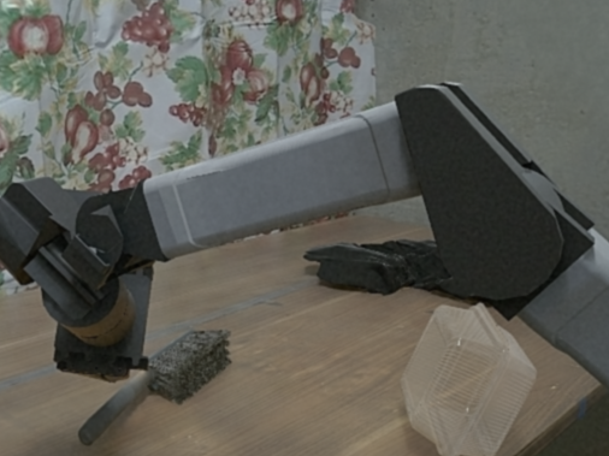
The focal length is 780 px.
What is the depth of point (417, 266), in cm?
129.5
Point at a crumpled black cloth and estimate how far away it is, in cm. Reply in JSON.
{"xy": [398, 272], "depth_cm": 125.6}
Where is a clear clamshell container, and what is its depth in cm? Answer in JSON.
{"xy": [488, 388], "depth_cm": 70.7}
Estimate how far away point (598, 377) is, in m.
0.424
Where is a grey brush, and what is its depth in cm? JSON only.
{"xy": [199, 350], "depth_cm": 88.8}
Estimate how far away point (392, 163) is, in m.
0.440
